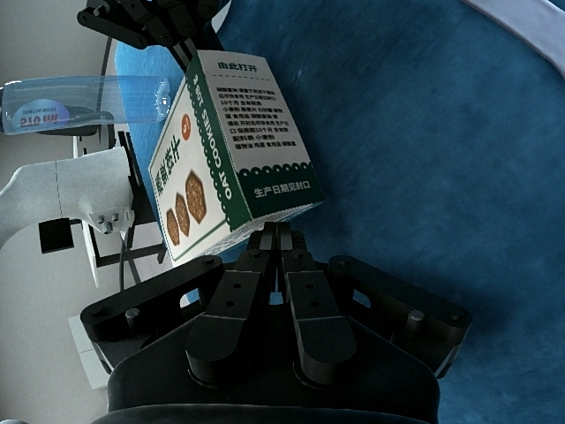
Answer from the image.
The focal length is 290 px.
left or right of the gripper, the clear water bottle located at (18, 105)? Left.
How far ahead along the tool axis is the clear water bottle located at (18, 105) from the TCP? Give it in meters. 0.070 m.
